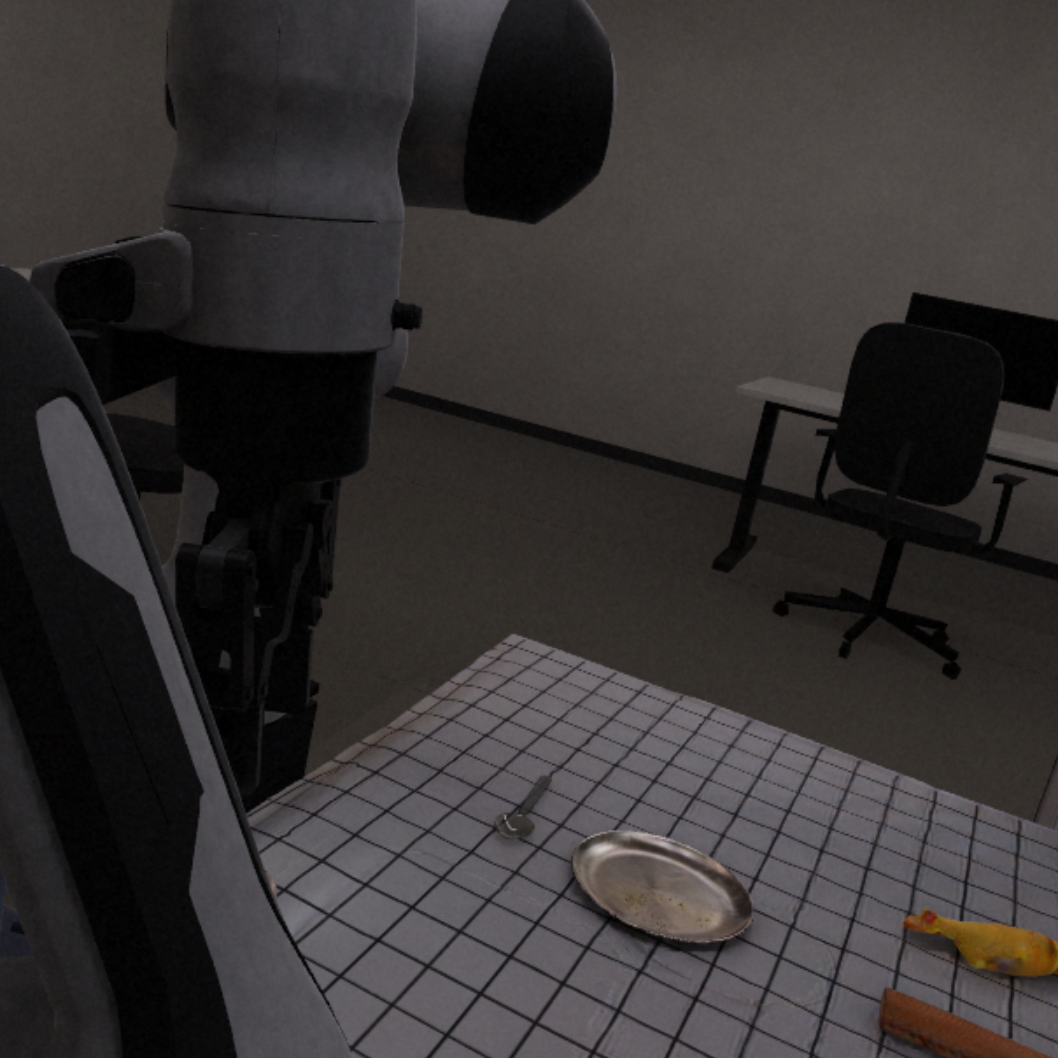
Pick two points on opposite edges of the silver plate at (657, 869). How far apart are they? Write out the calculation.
Physical size: about 13.8 cm
Edges: (573, 851), (751, 922)
Apparent size = sqrt((751 - 573)^2 + (922 - 851)^2) = 192 px
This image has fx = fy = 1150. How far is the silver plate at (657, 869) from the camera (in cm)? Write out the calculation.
Distance from the camera = focal length * physical size / apparent size = 1150 * 13.8 / 192 = 82.7 cm
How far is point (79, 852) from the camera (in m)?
0.22
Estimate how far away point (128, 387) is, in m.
0.43
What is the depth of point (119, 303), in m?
0.41
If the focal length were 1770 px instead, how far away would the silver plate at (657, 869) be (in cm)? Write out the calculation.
Distance from the camera = focal length * physical size / apparent size = 1770 * 13.8 / 192 = 127.2 cm
